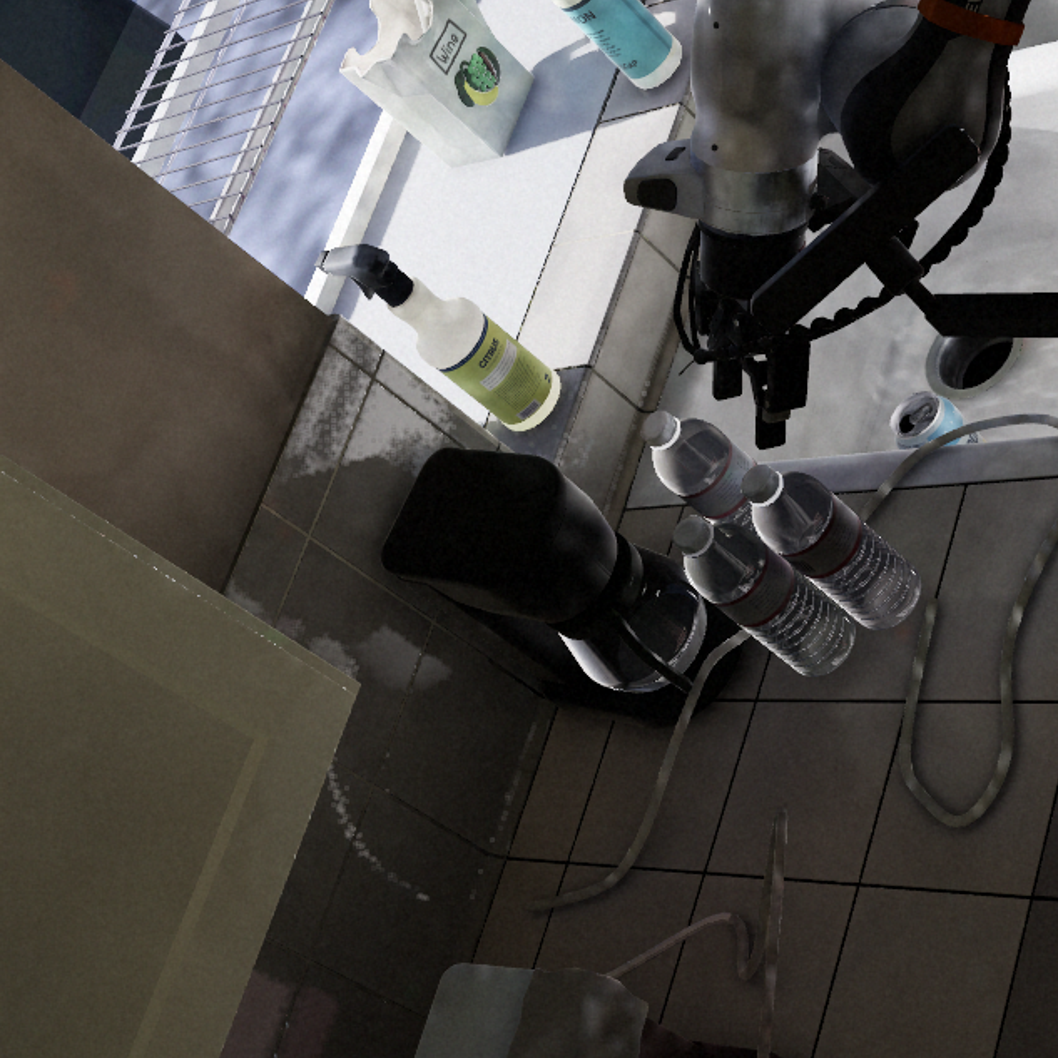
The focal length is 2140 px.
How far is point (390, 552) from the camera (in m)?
1.78
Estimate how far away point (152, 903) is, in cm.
125.0
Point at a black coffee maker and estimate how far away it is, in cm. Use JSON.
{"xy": [488, 522], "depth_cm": 172.3}
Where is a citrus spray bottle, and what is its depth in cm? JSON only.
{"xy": [452, 345], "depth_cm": 193.4}
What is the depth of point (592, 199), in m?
2.15
